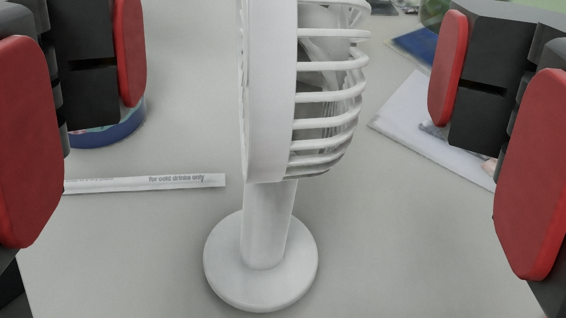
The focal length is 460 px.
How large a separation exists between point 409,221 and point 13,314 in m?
1.128

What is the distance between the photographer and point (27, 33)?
8.4cm

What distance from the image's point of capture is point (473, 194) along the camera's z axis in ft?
1.114

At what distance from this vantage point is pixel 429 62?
17.69 inches

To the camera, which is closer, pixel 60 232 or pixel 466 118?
pixel 466 118

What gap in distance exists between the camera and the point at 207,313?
0.267 m

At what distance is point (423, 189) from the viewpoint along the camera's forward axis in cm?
34.0

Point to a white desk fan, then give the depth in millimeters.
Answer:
[311,51], 133 millimeters

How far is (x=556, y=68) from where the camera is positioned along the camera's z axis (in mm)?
79

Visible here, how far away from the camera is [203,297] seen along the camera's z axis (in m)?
0.273

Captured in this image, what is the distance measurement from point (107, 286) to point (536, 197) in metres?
0.258

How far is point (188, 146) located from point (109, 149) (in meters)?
0.060

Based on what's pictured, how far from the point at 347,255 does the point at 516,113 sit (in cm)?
20.0

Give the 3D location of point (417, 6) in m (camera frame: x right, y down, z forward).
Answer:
(0.155, -0.176, 0.527)

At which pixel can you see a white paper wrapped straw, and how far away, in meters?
(68,188), 0.317 meters

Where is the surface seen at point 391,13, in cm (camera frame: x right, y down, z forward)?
(12.0, -16.2, 50.9)

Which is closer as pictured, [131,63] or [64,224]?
[131,63]

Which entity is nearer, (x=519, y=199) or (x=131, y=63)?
(x=519, y=199)

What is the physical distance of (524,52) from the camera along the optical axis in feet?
0.386
